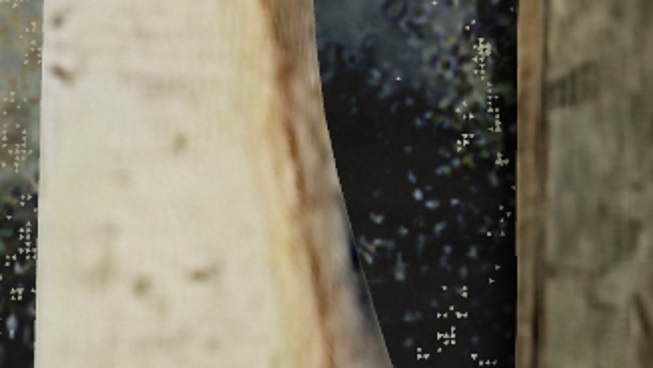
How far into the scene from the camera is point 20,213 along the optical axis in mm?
315

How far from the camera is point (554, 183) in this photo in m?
0.31

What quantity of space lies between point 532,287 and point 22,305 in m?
0.16

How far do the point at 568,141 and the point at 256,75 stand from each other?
0.13 m

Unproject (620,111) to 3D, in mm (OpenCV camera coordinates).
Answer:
(88, -22, 301)

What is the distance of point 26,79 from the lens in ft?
1.06

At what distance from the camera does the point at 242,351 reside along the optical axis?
201mm

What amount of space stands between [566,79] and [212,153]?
144 millimetres

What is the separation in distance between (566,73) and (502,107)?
30mm

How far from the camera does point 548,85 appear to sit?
1.022 feet

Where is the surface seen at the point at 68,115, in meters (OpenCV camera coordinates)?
(-0.054, -0.015, 0.203)

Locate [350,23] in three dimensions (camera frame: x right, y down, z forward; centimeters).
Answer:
(0.8, -5.5, 33.4)

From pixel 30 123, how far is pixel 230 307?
14.9cm

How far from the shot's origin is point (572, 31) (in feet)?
1.02

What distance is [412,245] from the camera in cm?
32.3

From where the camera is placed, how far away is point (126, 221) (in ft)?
0.66

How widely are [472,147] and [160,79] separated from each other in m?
0.15

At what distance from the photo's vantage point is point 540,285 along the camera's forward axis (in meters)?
0.30
